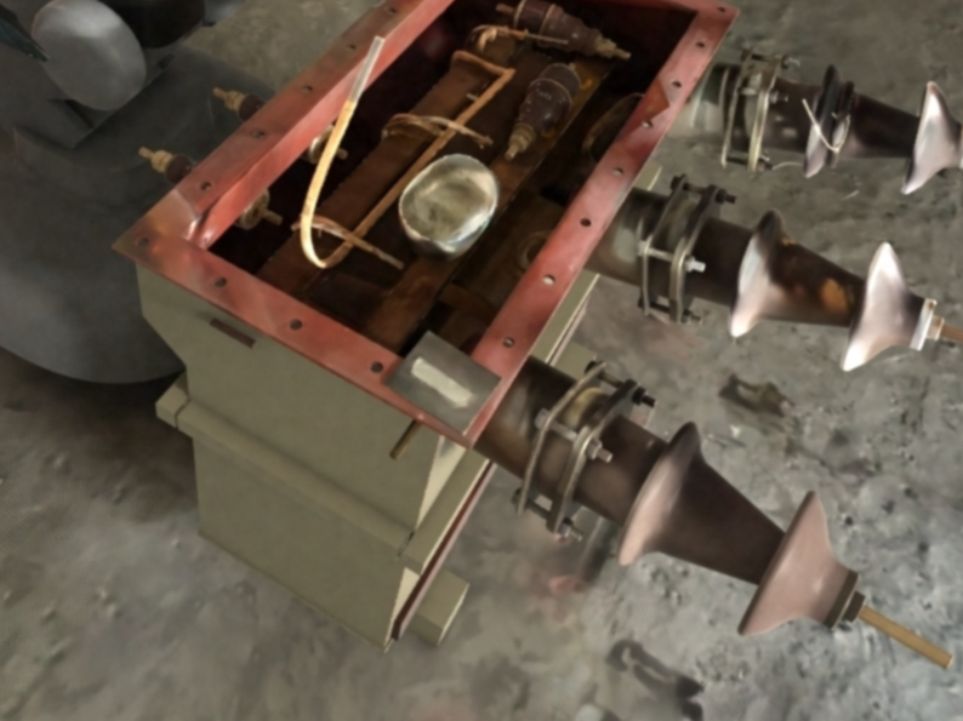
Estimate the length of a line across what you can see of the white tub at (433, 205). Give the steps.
Actual size ≈ 8.8 cm
Edges: (410, 183), (482, 230)
Size in the image = √((482 − 410)² + (230 − 183)²) = 86 px
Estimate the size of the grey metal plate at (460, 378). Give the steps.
Actual size ≈ 7.4 cm
Edges: (405, 357), (482, 407)
Size in the image = √((482 − 405)² + (407 − 357)²) = 92 px
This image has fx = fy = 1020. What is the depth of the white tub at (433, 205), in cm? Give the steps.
Distance from the camera = focal length × actual size / size in the image = 1020 × 8.8 / 86 = 104.4 cm
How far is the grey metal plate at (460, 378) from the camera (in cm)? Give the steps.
Distance from the camera = focal length × actual size / size in the image = 1020 × 7.4 / 92 = 82.0 cm
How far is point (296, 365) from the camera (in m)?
0.916
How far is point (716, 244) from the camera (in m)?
0.977
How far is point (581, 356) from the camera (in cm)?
158.5
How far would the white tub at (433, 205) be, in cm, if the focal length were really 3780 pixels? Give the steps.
Distance from the camera = focal length × actual size / size in the image = 3780 × 8.8 / 86 = 386.8 cm
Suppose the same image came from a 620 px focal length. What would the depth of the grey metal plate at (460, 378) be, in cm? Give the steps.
Distance from the camera = focal length × actual size / size in the image = 620 × 7.4 / 92 = 49.9 cm
